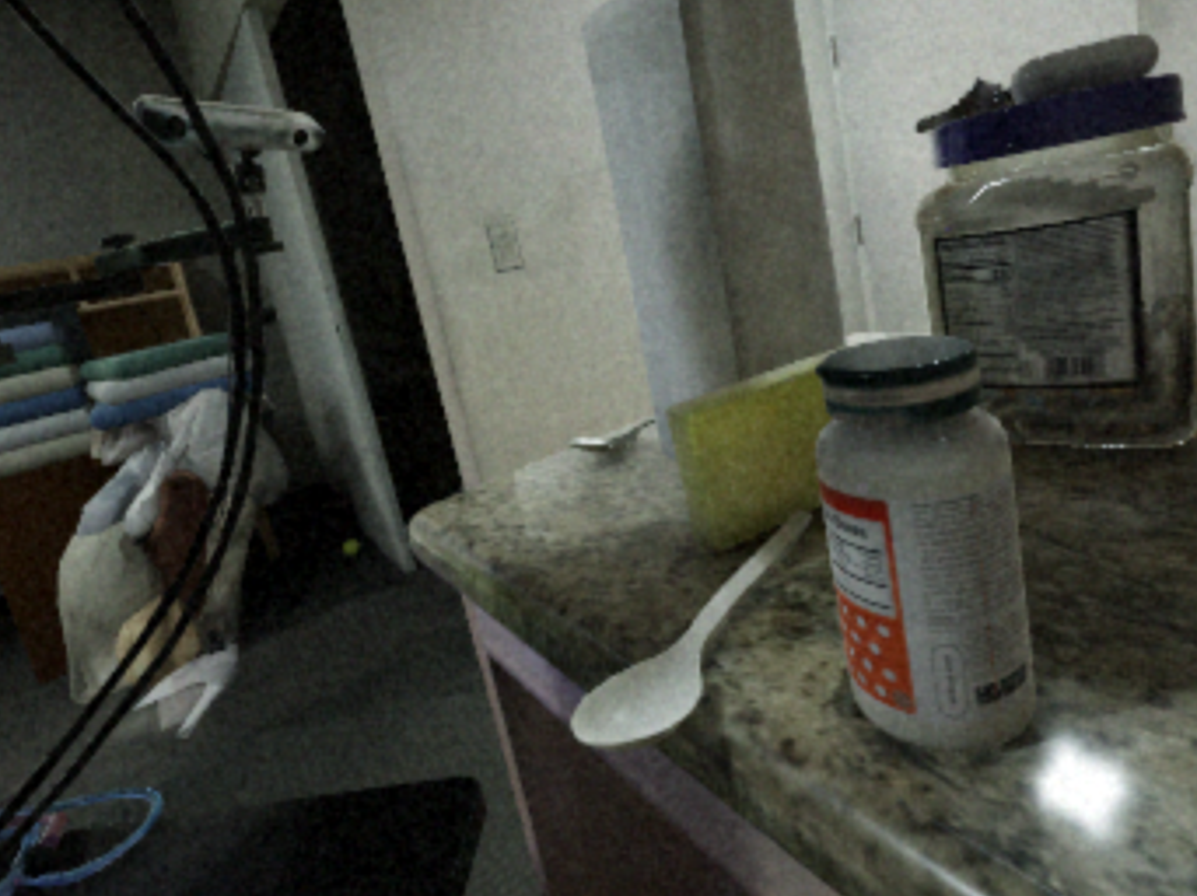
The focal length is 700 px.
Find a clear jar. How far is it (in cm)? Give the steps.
Position in the image: (1023, 253)
Edges: (1056, 147), (1071, 443)
Size in the image = √((1071 − 1056)² + (443 − 147)²) = 296 px
Actual size ≈ 14.5 cm
Distance = focal length × actual size / size in the image = 700 × 14.5 / 296 = 34.3 cm
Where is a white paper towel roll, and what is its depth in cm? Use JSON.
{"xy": [666, 75], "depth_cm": 38.3}
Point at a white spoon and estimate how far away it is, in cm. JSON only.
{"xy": [635, 712], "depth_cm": 22.9}
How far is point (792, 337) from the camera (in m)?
0.411
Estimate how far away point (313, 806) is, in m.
0.532
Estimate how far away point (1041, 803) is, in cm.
16.7
